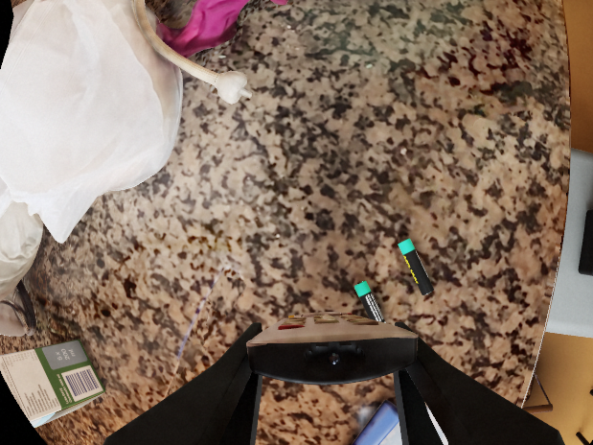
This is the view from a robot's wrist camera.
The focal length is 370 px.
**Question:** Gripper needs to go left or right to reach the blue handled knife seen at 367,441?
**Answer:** Right

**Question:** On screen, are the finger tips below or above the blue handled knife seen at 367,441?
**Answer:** Above

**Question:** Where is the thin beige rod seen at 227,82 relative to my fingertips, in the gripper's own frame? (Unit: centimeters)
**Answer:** Left: 7.7 cm; up: 7.0 cm; forward: 20.1 cm

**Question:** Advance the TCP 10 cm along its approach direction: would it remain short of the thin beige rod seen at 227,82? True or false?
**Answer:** True

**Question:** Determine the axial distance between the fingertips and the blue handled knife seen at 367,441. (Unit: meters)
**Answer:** 0.054 m

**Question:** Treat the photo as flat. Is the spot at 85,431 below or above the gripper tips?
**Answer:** Below

